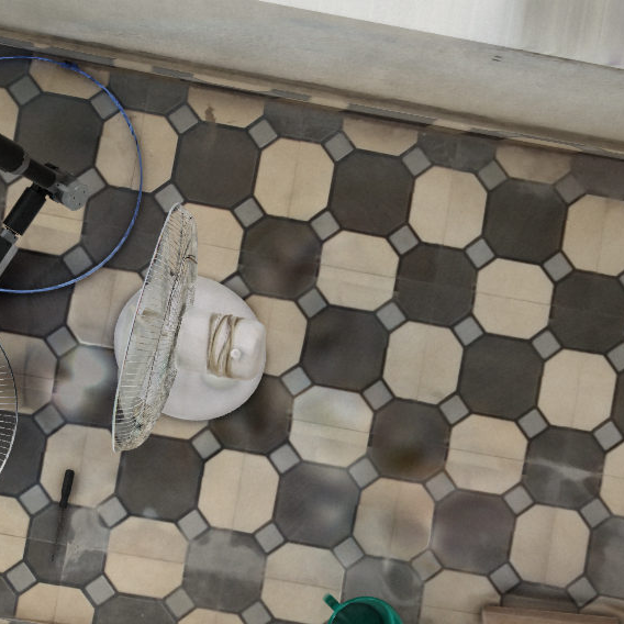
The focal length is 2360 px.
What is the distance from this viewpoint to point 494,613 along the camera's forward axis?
4.414 meters

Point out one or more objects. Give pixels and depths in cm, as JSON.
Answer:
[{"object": "blue ring", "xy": [68, 64], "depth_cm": 442.1}]

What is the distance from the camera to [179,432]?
441.9cm

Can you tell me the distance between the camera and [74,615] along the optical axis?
4.389 m

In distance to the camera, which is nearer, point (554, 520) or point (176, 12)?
point (176, 12)

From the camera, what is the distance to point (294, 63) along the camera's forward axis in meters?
4.152

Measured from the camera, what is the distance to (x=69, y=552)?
4.395m

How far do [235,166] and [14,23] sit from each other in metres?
0.502

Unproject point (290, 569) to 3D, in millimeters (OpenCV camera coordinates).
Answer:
(-40, 481, 4422)

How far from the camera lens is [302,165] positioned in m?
4.458

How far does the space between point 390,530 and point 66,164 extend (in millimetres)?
916

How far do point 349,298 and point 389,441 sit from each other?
27.9cm

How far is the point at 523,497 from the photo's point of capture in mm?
4463

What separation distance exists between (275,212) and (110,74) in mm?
404

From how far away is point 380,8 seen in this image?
3651 mm

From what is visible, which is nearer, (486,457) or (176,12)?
(176,12)

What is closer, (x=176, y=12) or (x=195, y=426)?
(x=176, y=12)

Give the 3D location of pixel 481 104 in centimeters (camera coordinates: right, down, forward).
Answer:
(30.5, -37.2, 424.6)
